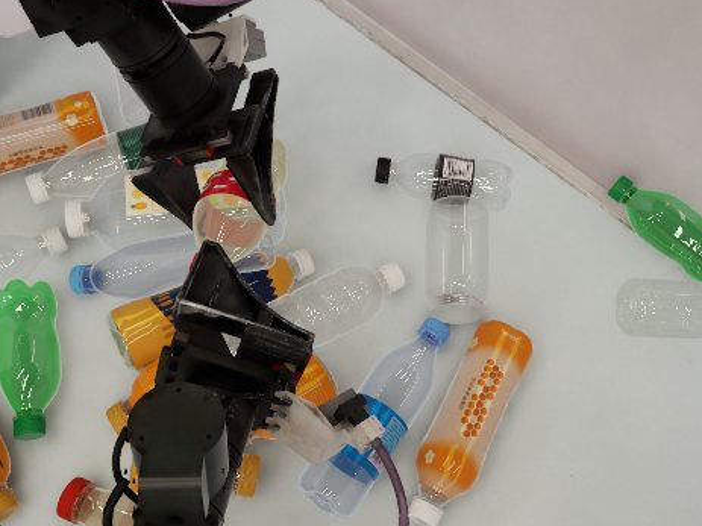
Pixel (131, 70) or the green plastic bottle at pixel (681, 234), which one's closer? pixel (131, 70)
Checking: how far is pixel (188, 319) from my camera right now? roughly 58.8 cm
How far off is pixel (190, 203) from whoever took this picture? roughly 70.2 cm
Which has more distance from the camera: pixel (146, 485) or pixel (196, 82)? pixel (196, 82)
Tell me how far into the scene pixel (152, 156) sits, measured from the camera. roughly 64.6 cm
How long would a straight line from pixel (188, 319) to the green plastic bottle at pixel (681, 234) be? roughly 61.1 cm
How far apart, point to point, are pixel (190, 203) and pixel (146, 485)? roughly 29.7 cm
